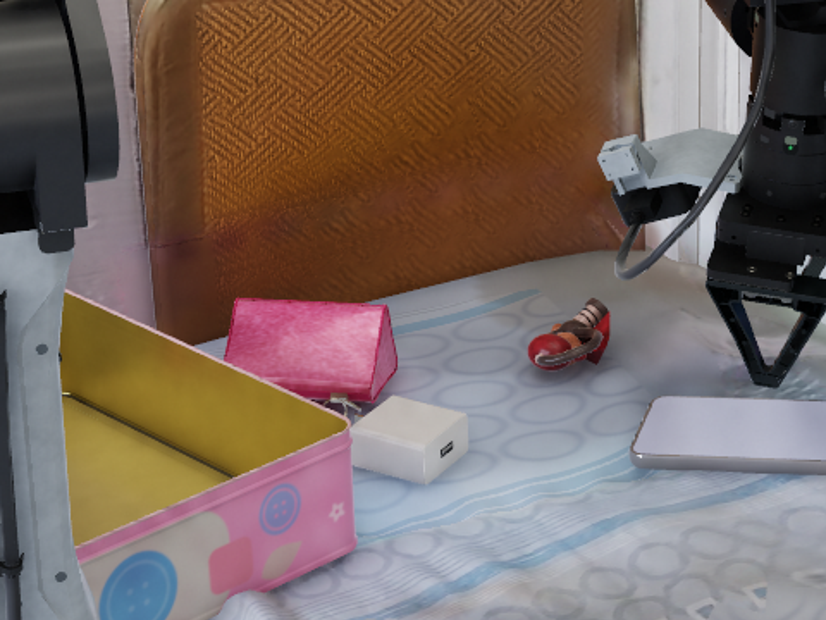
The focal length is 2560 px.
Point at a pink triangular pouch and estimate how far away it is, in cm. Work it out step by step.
Location: (357, 359)
Edges: (225, 353), (397, 361)
Apparent size = sqrt((397 - 225)**2 + (361 - 353)**2) = 172 px
Physical size ~ 10.4 cm
Distance from the camera = focal length * physical size / apparent size = 2560 * 10.4 / 172 = 154.8 cm
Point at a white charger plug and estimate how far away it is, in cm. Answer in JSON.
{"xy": [403, 431], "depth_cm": 143.9}
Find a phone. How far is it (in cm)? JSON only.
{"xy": [737, 438], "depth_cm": 145.4}
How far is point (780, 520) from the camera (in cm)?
138.6
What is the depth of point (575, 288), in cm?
168.2
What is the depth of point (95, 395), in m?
1.50
